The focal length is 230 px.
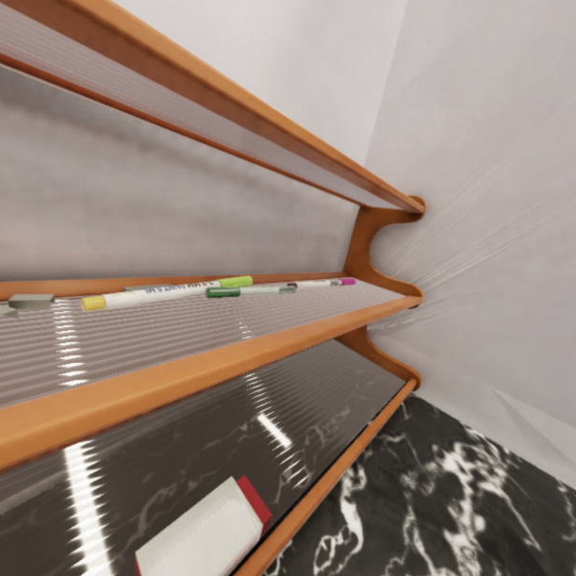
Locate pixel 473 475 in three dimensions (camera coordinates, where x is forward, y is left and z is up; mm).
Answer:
(267, -211, -212)

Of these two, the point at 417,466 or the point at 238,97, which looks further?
the point at 417,466

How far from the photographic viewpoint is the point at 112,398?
8.3cm

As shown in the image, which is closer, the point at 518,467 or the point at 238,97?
the point at 238,97

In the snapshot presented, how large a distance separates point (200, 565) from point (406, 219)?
0.432 metres

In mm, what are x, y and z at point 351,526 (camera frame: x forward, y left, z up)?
(199, -54, -203)

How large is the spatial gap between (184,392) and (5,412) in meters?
0.054

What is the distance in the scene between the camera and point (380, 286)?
40.4 centimetres

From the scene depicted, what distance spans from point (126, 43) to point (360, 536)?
0.338 meters

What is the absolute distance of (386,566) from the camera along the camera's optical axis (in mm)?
180

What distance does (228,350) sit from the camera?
0.424ft

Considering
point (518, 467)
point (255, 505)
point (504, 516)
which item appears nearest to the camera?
point (255, 505)

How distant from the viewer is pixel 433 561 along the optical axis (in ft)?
0.620

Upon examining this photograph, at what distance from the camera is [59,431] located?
0.233ft

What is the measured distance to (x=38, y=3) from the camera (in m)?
0.069

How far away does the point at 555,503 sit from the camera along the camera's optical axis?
10.07 inches

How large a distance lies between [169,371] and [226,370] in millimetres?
26
